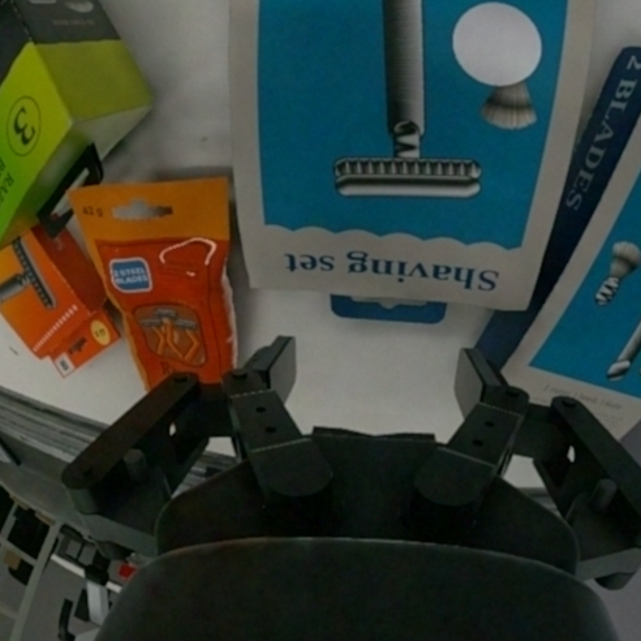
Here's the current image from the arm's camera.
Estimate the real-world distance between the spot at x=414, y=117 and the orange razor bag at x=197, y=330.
About 14.1 centimetres.
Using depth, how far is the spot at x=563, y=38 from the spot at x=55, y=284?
About 25.6 centimetres.
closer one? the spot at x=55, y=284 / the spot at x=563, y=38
The spot at x=563, y=38.
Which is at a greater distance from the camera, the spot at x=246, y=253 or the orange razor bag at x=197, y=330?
The orange razor bag at x=197, y=330.
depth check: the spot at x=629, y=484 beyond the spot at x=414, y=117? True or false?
False.
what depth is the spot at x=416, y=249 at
About 12.4 centimetres.
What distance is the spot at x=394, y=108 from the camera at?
About 9.8 centimetres.
